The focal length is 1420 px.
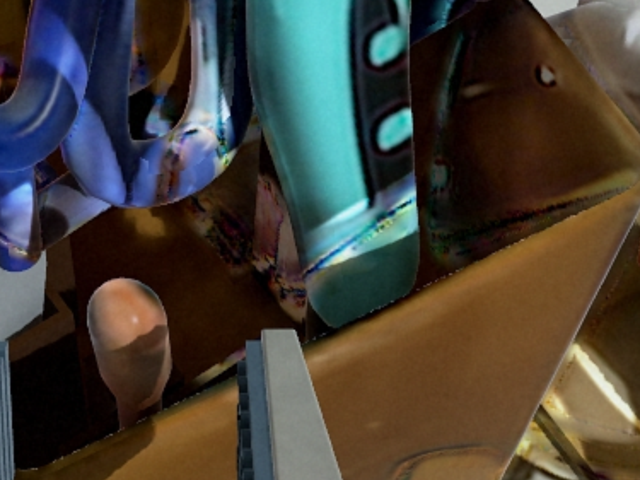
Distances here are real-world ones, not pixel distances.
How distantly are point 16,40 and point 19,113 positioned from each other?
4.5 cm

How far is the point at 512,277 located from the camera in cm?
24.2

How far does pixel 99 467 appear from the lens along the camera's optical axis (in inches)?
8.46

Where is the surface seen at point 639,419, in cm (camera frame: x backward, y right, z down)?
(-35.8, 7.7, 4.3)

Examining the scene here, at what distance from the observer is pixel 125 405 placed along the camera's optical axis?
0.221m

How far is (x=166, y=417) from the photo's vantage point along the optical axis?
216 mm

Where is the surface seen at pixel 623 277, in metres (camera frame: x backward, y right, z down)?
(-0.379, 0.079, 0.009)

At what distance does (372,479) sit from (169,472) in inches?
2.60

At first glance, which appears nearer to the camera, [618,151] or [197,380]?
[618,151]

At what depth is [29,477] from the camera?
209 mm

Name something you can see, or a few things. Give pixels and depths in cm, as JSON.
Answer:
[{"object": "blue handled scissors", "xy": [62, 53], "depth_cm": 23.3}]

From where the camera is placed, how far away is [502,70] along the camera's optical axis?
0.911 ft

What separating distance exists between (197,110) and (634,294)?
0.509ft

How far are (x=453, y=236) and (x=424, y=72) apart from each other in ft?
0.125

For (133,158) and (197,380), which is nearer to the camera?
(133,158)

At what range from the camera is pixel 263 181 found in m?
0.333

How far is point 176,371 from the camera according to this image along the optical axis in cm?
28.3
